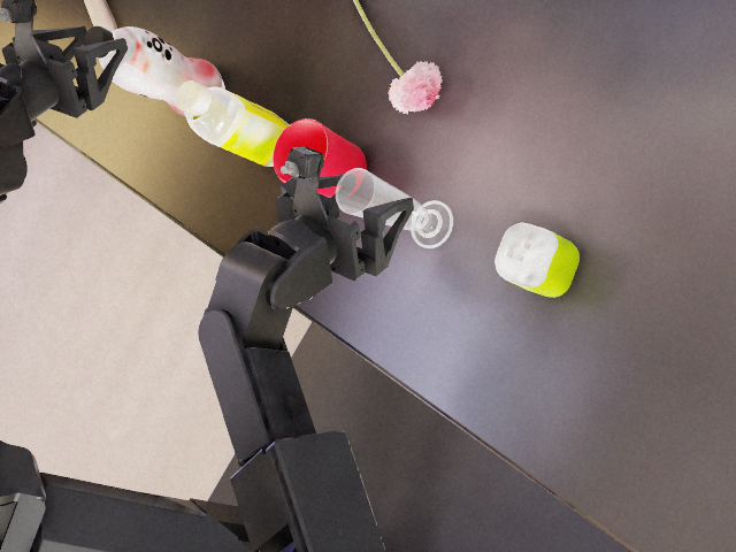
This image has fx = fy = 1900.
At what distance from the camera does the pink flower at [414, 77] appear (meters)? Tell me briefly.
2.02 m.

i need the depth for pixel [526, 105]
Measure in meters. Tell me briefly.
2.00 m, roughly.

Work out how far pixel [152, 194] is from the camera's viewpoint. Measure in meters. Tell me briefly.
The depth is 2.26 m.

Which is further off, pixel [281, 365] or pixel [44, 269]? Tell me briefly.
Pixel [44, 269] is farther.

